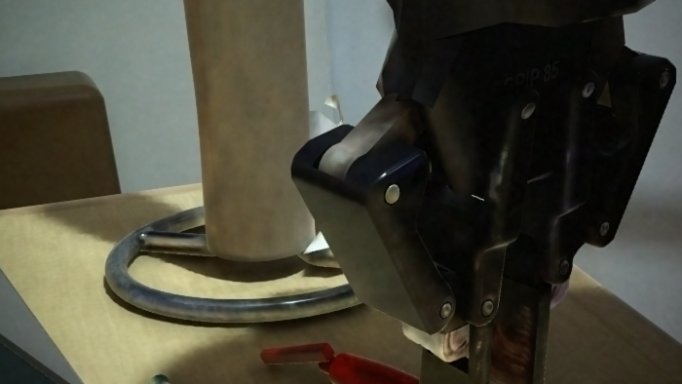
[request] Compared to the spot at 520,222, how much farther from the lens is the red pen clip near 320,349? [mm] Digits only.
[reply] 78
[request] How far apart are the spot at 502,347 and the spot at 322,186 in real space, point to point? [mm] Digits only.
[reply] 108
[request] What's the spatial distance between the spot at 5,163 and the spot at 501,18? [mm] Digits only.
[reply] 1068
